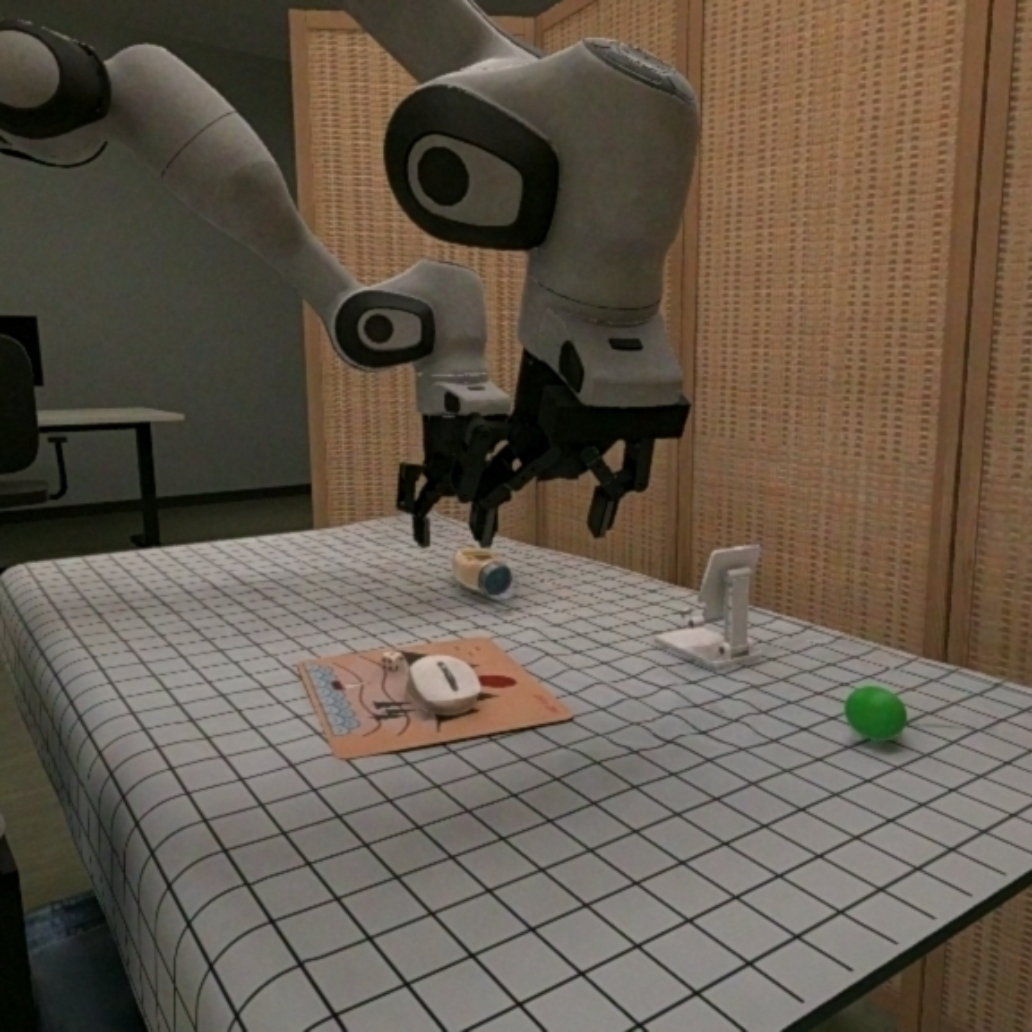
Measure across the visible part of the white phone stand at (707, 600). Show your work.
True size ≈ 10.8 cm
Opposite edges: (707, 563), (707, 666)
Size in the image = 666 - 563 = 103 px
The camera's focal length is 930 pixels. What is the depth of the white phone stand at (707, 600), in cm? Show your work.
Distance from the camera = focal length * true size / size in the image = 930 * 10.8 / 103 = 97.5 cm
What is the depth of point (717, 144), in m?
1.479
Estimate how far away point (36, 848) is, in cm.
198.1
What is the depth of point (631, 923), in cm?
52.6
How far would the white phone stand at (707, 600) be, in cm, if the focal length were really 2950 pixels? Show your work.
Distance from the camera = focal length * true size / size in the image = 2950 * 10.8 / 103 = 309.3 cm
